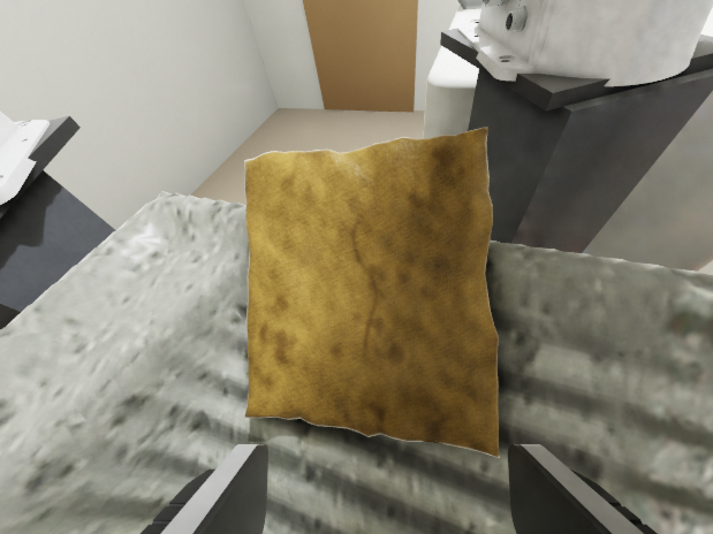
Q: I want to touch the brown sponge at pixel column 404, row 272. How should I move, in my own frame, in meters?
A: 0.011 right, then 0.057 up, then 0.043 forward
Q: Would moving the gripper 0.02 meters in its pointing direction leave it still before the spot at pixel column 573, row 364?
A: yep
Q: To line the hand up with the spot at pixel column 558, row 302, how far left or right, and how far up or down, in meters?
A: 0.072 right, then 0.044 up
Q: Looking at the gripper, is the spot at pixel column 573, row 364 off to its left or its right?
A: right
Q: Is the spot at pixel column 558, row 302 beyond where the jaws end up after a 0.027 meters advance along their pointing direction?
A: yep
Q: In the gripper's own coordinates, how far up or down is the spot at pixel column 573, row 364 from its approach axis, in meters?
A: 0.019 up
